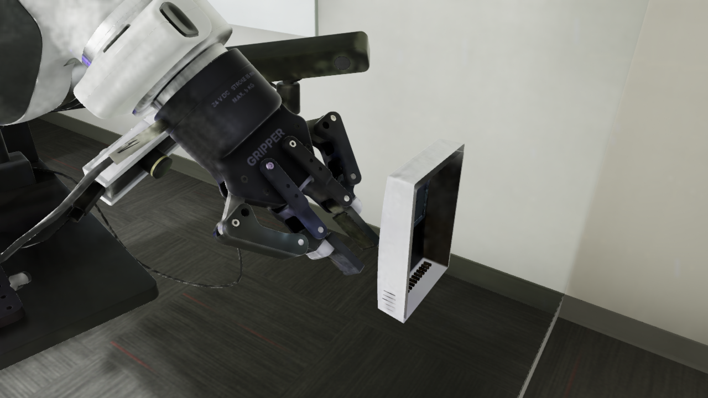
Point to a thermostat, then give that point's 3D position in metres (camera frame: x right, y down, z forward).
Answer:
(436, 169), at (0.056, -0.020, 0.342)

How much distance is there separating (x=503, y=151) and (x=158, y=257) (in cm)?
146.0

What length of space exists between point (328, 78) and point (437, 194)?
1668 mm

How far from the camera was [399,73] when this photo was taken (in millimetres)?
1805

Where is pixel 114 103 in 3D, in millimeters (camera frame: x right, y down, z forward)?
(-125, -50, 261)

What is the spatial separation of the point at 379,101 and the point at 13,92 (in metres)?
1.643

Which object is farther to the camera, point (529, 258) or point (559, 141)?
point (529, 258)

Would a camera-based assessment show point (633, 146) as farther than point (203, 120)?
Yes

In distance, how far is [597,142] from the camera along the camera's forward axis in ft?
4.997

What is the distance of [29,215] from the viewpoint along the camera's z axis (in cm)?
76.5

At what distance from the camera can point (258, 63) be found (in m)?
0.514

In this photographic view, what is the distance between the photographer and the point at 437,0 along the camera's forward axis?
1619 mm

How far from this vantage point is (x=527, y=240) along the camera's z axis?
1.788 meters

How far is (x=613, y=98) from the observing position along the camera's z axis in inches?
57.04

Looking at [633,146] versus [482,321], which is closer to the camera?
[633,146]

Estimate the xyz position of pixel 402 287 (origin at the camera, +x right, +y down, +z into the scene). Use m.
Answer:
(0.035, 0.063, 0.351)

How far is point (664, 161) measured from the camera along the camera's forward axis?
144.1cm

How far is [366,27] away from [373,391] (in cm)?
124.3
